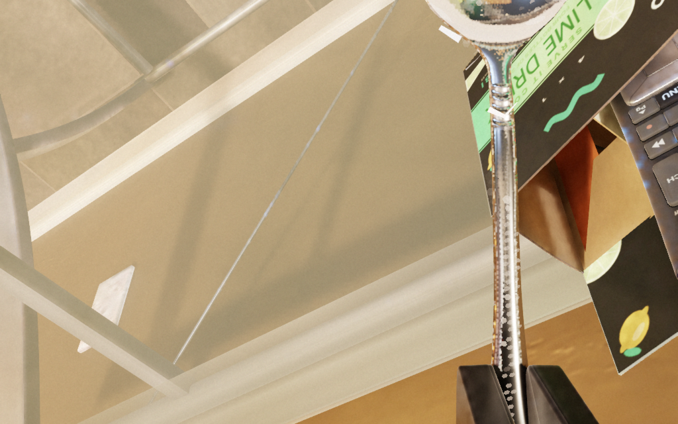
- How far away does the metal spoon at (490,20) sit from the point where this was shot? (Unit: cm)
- 18.5 cm from the camera.
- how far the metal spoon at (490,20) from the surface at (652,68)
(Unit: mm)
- Best guess: 125 mm.
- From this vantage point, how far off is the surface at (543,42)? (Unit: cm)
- Close to 33.3 cm.
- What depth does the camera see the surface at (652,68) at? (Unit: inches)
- Looks like 11.1 in.
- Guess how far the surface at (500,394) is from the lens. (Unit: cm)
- It's about 14.8 cm away.
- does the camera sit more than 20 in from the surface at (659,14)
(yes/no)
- no
